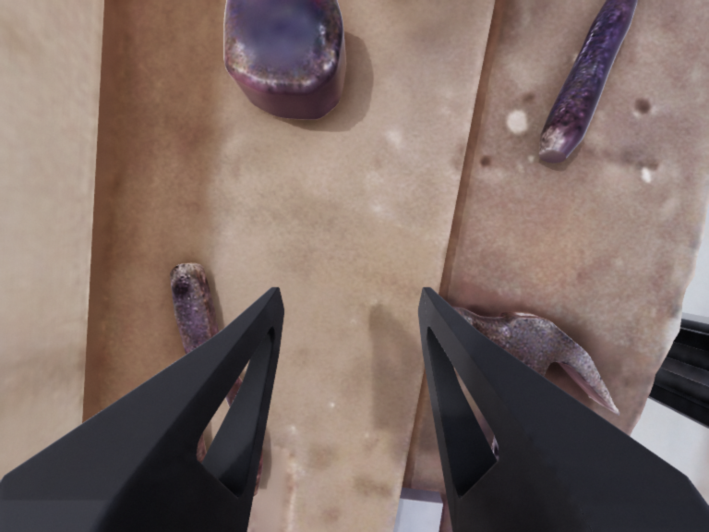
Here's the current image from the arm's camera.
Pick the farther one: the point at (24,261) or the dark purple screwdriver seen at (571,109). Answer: the dark purple screwdriver seen at (571,109)
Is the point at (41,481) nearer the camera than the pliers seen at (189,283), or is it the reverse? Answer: the point at (41,481)
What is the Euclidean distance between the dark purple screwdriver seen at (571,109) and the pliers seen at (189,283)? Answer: approx. 10.4 inches
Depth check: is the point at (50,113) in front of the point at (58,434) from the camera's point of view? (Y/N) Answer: Y
